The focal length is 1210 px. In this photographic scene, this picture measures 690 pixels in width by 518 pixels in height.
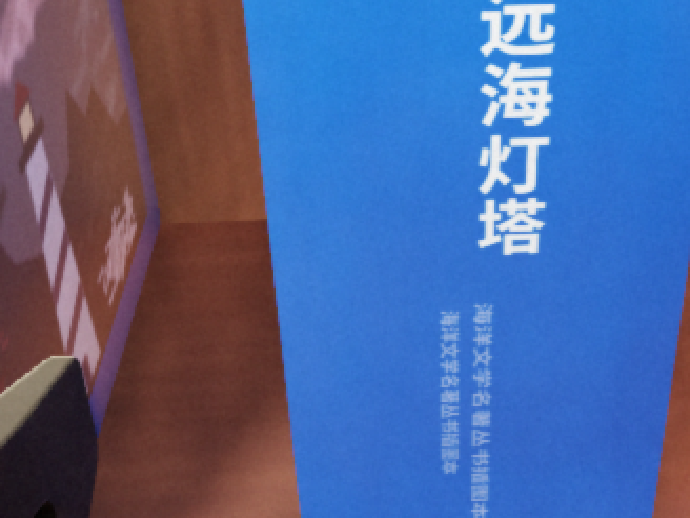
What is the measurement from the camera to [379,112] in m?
0.128

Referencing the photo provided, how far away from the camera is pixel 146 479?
0.813ft

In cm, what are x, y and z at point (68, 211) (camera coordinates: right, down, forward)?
(-5.3, -0.9, 23.9)

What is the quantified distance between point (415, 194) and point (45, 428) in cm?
4.6

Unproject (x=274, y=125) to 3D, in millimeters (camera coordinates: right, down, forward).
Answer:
(-7, -14, 131)

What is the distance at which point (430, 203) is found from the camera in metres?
0.134

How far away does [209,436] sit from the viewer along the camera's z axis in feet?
0.840

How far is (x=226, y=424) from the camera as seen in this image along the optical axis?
0.849 ft

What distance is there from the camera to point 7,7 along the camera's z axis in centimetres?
20.6

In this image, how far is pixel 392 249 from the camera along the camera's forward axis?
0.138 metres

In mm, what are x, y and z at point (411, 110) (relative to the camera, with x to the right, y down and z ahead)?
(7, -16, 127)

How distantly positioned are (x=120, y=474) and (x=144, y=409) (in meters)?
0.019

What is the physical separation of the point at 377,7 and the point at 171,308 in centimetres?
18.0

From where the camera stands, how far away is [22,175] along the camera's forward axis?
212 mm

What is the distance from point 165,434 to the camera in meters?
0.257
